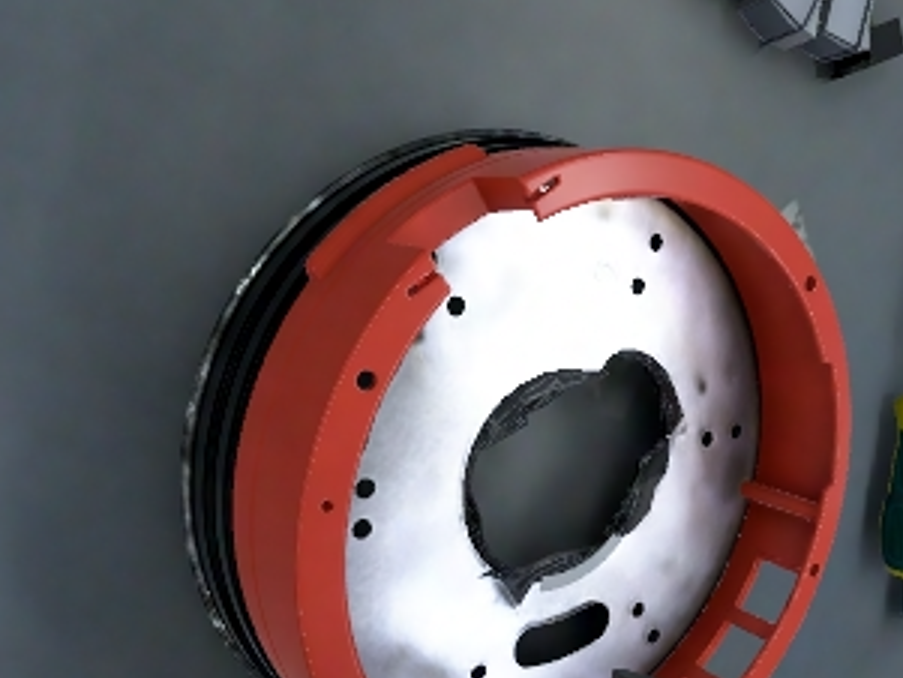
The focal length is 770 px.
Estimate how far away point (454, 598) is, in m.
0.259
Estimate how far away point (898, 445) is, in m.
0.435
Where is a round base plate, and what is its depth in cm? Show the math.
Location: (739, 271)
Edges: (180, 463), (848, 463)
Size in the image = 848 - 180 = 668 px
Real size ≈ 24.1 cm
Depth = focal length · real size / size in the image = 770 · 24.1 / 668 = 27.8 cm
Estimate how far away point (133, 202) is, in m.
0.213
